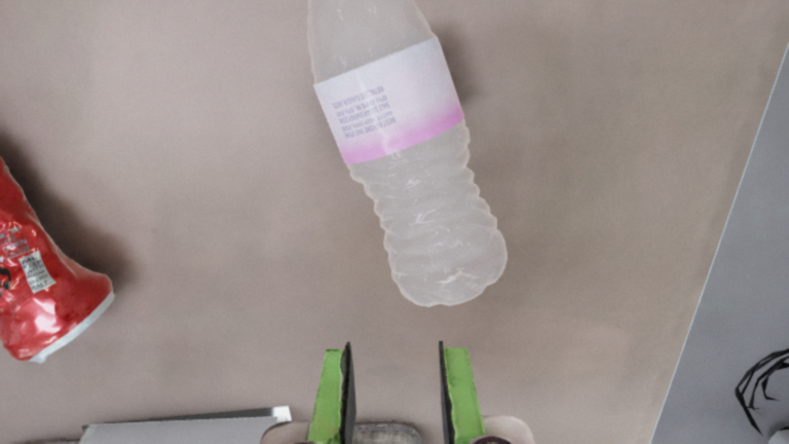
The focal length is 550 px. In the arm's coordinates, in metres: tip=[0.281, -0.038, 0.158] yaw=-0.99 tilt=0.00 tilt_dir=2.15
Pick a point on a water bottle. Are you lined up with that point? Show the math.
Water bottle: at (412, 132)
Spot straight below the gripper: (394, 251)
Gap right in the picture ≈ 0.010 m
Gap up in the picture ≈ 0.056 m
Picture right, in the arm's axes = (cos(yaw), sin(yaw)) = (cos(-0.99), sin(-0.99)) = (0.549, -0.836)
Picture up, in the arm's axes = (-sin(yaw), cos(yaw)) = (0.836, 0.549)
Move = gap right × picture right + gap up × picture up = 0.010 × (0.549, -0.836) + 0.056 × (0.836, 0.549) = (0.052, 0.022) m
Goal = tip + move = (0.281, -0.038) + (0.052, 0.022) = (0.333, -0.016) m
Length of the move = √(0.052² + 0.022²) = 0.056 m
Lined up (within 0.02 m)? 0.056 ≥ 0.02, so no
